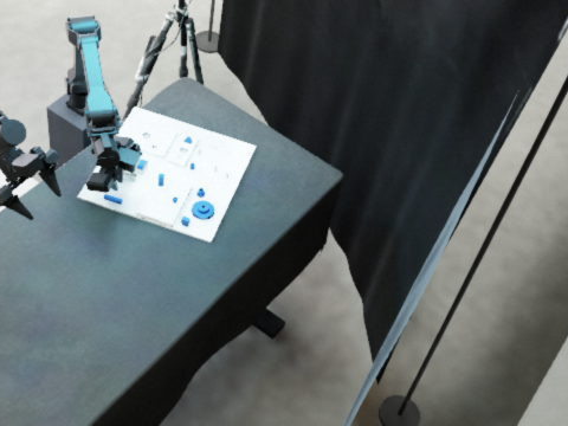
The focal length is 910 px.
Operator: Which sits further from the lens, the spot at (1, 181) or the white task board located at (169, 157)?
Robot: The spot at (1, 181)
Operator: Say how far the spot at (1, 181) is from the white task board located at (169, 157). Give it in cm.
Robot: Approximately 84 centimeters
Operator: the spot at (431, 395) further from lens than the spot at (260, 116)
Return a boolean.
Robot: False
Operator: How far back from the lens is the spot at (481, 204), in cm?
Robot: Approximately 369 centimeters
Operator: How far away does the spot at (445, 354) sit from the point where this was shot, in cm?
Robot: Approximately 320 centimeters
Operator: If I'm looking through this camera, how far away is the spot at (400, 362), in cm?
Robot: Approximately 316 centimeters
Operator: Find the depth of the spot at (44, 194). Give it in cm.
Robot: Approximately 246 centimeters
